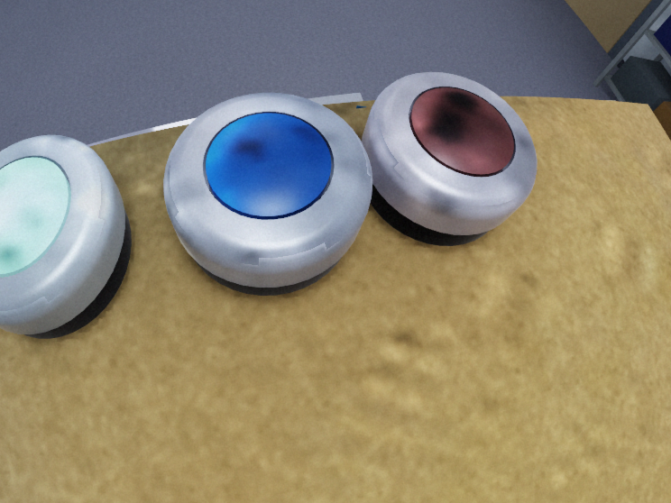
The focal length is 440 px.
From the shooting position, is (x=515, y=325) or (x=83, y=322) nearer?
(x=83, y=322)

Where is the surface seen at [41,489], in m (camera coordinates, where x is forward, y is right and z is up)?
(0.119, -0.110, -0.084)

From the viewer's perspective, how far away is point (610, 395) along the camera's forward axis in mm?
164

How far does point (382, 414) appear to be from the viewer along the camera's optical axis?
0.490ft

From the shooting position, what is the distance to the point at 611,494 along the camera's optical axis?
145mm

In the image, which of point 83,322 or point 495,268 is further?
point 495,268

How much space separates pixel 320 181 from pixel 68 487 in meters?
0.14

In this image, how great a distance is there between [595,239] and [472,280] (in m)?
0.08

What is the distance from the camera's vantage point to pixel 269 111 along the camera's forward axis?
149mm

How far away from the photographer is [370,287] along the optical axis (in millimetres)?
168

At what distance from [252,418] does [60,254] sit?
84 mm

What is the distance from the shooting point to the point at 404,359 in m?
0.16

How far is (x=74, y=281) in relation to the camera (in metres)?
0.12

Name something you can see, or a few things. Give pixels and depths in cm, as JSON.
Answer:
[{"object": "blue button lens", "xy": [261, 187], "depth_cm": 13.4}, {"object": "red button lens", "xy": [443, 120], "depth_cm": 15.6}, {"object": "silver button", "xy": [81, 289], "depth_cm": 12.4}]

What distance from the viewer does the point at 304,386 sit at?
15.0 cm

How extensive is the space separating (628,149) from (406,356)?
0.673 feet

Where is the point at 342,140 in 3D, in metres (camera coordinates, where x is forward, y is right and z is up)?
(0.148, 0.002, 0.039)

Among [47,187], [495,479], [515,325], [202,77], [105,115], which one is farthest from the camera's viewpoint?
[202,77]
